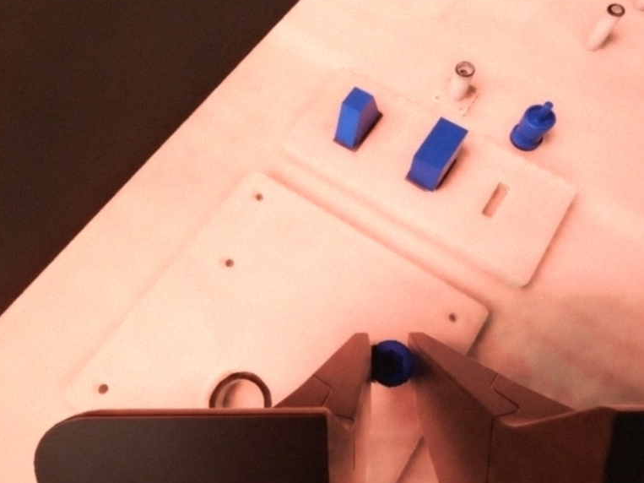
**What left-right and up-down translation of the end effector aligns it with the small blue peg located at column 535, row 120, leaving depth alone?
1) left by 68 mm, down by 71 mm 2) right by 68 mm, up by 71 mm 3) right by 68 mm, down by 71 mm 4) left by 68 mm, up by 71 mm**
2)

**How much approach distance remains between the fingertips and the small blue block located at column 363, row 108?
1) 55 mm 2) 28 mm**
1)

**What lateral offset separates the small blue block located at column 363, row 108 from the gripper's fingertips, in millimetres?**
Left by 5 mm

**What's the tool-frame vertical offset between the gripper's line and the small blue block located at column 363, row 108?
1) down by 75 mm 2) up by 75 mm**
2)

